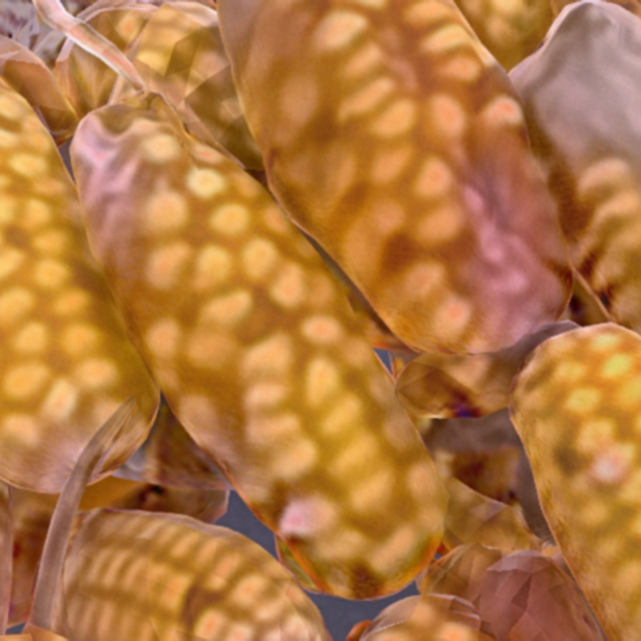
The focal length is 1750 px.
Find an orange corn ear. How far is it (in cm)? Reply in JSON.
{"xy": [448, 249], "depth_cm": 24.2}
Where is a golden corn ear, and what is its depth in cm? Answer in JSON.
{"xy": [187, 221], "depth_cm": 24.7}
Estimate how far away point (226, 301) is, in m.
0.25
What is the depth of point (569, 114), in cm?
24.9
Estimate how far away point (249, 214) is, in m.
0.25
